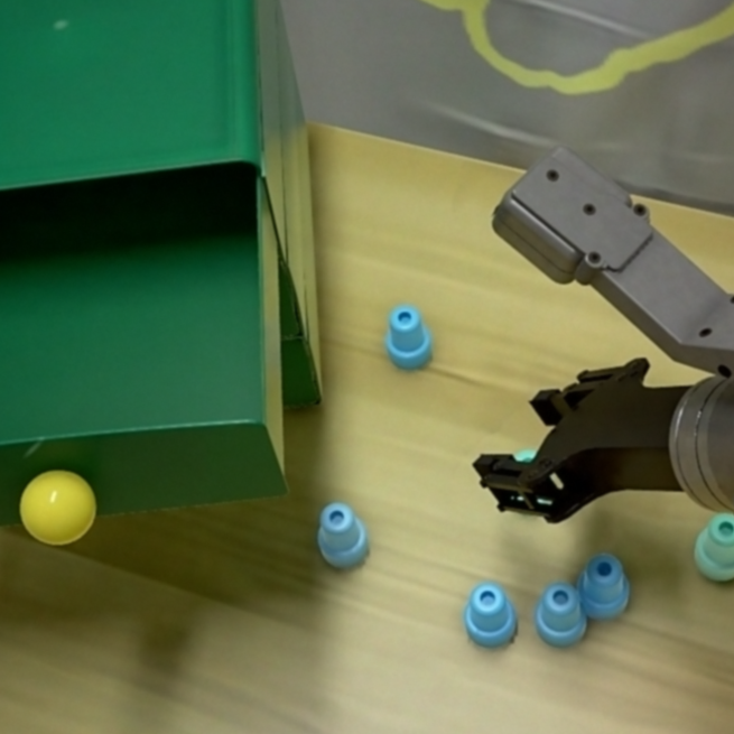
- Range to the blue stepped cylinder at pixel (402, 332)?
1. 8.600 metres
2. 0.834 metres
3. 1.816 metres
4. 3.952 metres
- 2
- what is distance of the spot at pixel (513, 604) to the camera
1. 0.781 metres
2. 3.583 metres
3. 1.673 metres
- 1
- Quick one: depth of the mint green stepped cylinder at pixel (711, 557)?
1. 0.168 metres
2. 1.628 metres
3. 0.358 metres
4. 0.763 metres
- 4
